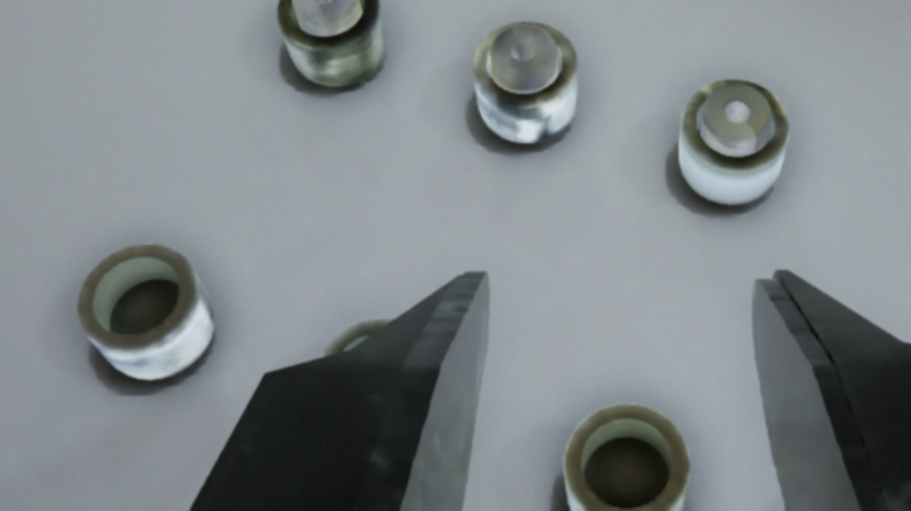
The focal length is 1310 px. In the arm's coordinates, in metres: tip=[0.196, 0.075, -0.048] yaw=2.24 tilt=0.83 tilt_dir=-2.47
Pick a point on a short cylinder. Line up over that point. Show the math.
Short cylinder: pixel (525, 47)
Where the gripper would land: (619, 417)
Gap right in the image ≈ -0.013 m
Gap up in the image ≈ 0.053 m
Image right, in the arm's axes = (cos(yaw), sin(yaw)) = (cos(2.24), sin(2.24)) = (-0.620, 0.784)
Image up, in the arm's axes = (-sin(yaw), cos(yaw)) = (-0.784, -0.620)
Move = gap right * image right + gap up * image up = -0.013 * (-0.620, 0.784) + 0.053 * (-0.784, -0.620) = (-0.033, -0.043) m
Target = tip + move = (0.196, 0.075) + (-0.033, -0.043) = (0.163, 0.032) m
Length of the move = sqrt((-0.033)^2 + (-0.043)^2) = 0.054 m
Lined up before moving (within 0.02 m)? 0.054 >= 0.02, so no
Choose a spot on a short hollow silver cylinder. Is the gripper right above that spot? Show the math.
Short hollow silver cylinder: pixel (151, 289)
Where the gripper would land: (619, 417)
Gap right in the image ≈ -0.061 m
Gap up in the image ≈ 0.019 m
Image right, in the arm's axes = (cos(yaw), sin(yaw)) = (cos(2.24), sin(2.24)) = (-0.620, 0.784)
Image up, in the arm's axes = (-sin(yaw), cos(yaw)) = (-0.784, -0.620)
Move = gap right * image right + gap up * image up = -0.061 * (-0.620, 0.784) + 0.019 * (-0.784, -0.620) = (0.023, -0.060) m
Target = tip + move = (0.196, 0.075) + (0.023, -0.060) = (0.219, 0.015) m
Length of the move = sqrt(0.023^2 + (-0.060)^2) = 0.064 m
Lined up (within 0.02 m)? 0.064 >= 0.02, so no
